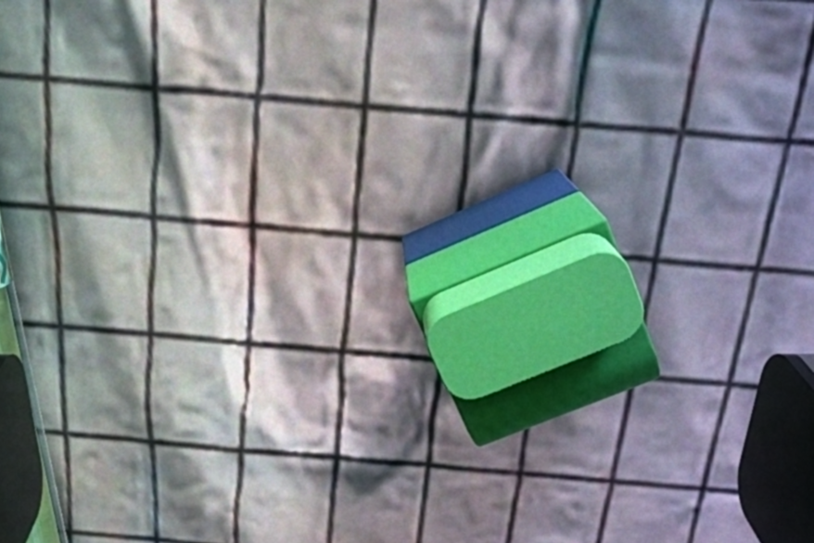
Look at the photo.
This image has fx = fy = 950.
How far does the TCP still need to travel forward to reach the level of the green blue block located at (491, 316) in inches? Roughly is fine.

5 inches along the approach axis.

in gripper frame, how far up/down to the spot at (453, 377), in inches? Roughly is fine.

Move 3 inches down.

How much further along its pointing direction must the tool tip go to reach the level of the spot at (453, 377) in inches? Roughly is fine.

Around 5 inches forward.

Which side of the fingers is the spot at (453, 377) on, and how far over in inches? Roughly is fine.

It's 1 inch to the right.

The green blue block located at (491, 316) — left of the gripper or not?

no

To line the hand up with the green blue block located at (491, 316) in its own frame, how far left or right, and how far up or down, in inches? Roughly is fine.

Shift 1 inch right and 2 inches down.

